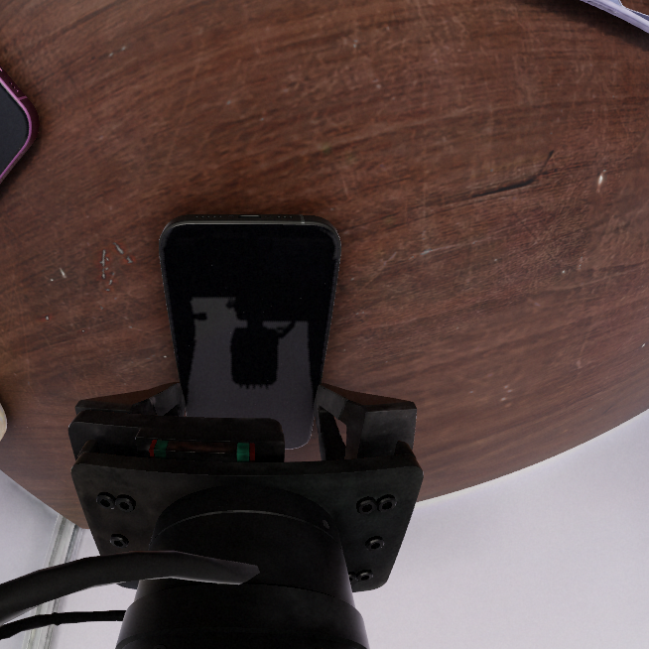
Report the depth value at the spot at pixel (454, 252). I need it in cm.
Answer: about 16.6 cm
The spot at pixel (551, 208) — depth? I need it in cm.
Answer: about 15.6 cm
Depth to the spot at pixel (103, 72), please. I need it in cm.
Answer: about 9.7 cm
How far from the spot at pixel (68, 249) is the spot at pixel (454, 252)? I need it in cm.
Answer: about 17.4 cm
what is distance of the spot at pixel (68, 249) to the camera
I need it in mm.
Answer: about 139 mm
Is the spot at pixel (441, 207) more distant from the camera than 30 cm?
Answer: no
